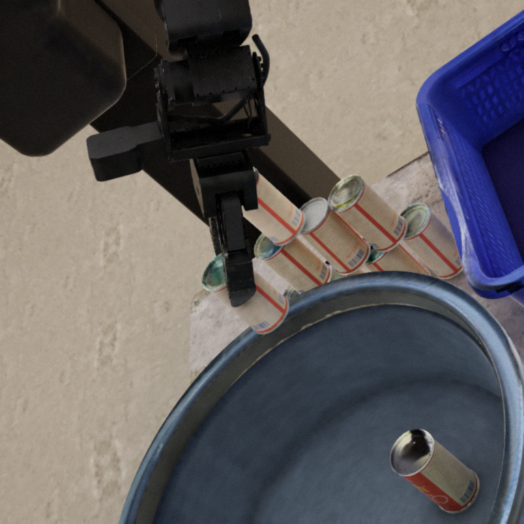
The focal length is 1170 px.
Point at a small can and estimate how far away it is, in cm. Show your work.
Pixel: (425, 458)
Edge pixels: (397, 439), (472, 503)
Apparent size = √((472 - 397)² + (503 - 439)²) = 99 px
True size ≈ 10.1 cm
Distance = focal length · true size / apparent size = 1170 · 10.1 / 99 = 119.4 cm
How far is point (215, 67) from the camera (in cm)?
108.8
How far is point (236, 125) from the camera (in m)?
1.160
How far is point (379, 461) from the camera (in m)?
1.304
